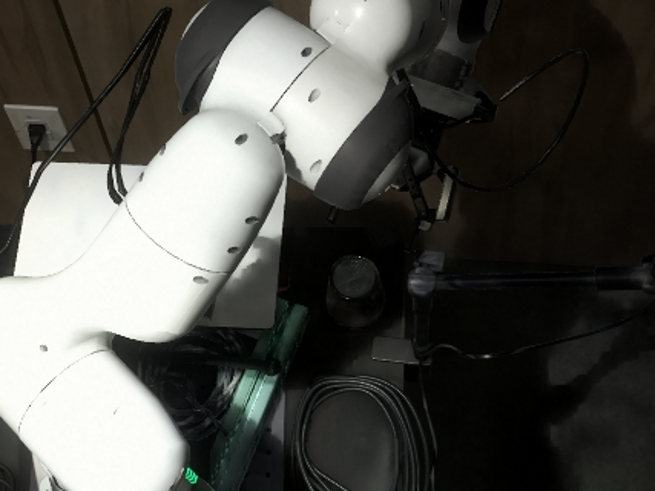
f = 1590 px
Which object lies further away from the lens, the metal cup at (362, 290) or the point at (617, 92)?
The point at (617, 92)
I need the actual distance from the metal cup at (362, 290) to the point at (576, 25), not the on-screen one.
0.53 m
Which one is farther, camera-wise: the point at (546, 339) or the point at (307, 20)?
The point at (546, 339)
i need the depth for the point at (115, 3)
2.10 m
